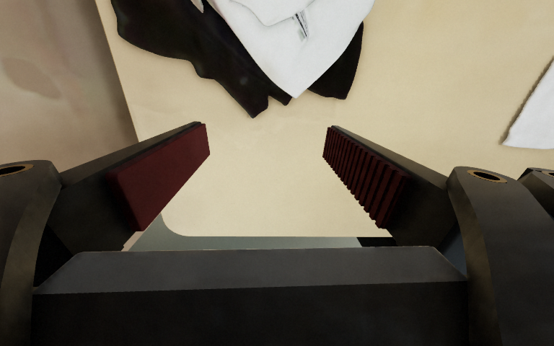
What's the distance from my viewpoint to the crumpled white cloth located at (310, 50)? Use a full sentence. -> The camera is separated from the crumpled white cloth located at (310, 50) by 174 millimetres.
Which is further off, the spot at (242, 65) or the spot at (245, 182)? Use a full sentence. -> Between the spot at (245, 182) and the spot at (242, 65), the one that lies farther from the camera is the spot at (245, 182).
farther from camera: the spot at (231, 25) or the spot at (393, 342)? Use a full sentence. -> For the spot at (231, 25) versus the spot at (393, 342), the deeper object is the spot at (231, 25).
The spot at (48, 95) is it farther from camera than the spot at (76, 327)? -> yes
Please determine how far apart the crumpled white cloth located at (310, 50) and the spot at (393, 342) are. Use a full sentence. -> The segment joining the crumpled white cloth located at (310, 50) and the spot at (393, 342) has a length of 216 millimetres.
What's the range from the camera to the spot at (405, 339)? Use a full sentence. -> The spot at (405, 339) sits 15 millimetres from the camera.
What is the direct line distance between the spot at (245, 182) and the spot at (242, 65)? Use a full sentence. -> Between the spot at (245, 182) and the spot at (242, 65), the distance is 195 millimetres.
